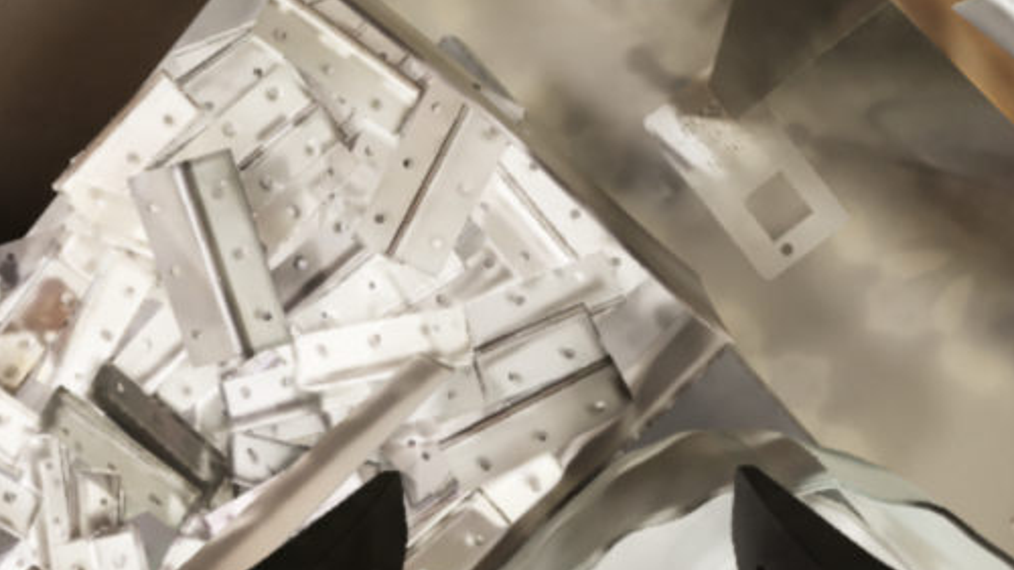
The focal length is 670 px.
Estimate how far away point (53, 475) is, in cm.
27.8
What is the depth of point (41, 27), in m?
0.236
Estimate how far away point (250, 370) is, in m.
0.291
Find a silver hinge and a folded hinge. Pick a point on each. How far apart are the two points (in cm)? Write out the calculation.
Silver hinge: pixel (209, 230), depth ≈ 23.5 cm
Folded hinge: pixel (347, 59), depth ≈ 25.5 cm
Offset across the image ≈ 7.7 cm
Depth offset = 25.5 - 23.5 = 2.0 cm
Straight-line distance = √(offset across the image² + depth offset²) = √(7.7² + 2.0²) = 8.0 cm
